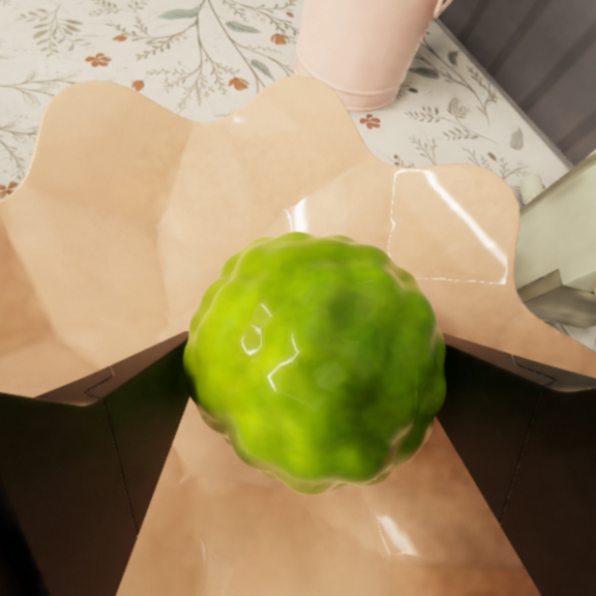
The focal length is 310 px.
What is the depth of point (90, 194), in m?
0.135
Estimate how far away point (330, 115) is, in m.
0.146
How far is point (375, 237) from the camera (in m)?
0.159
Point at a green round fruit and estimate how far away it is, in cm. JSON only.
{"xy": [367, 347], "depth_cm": 6.4}
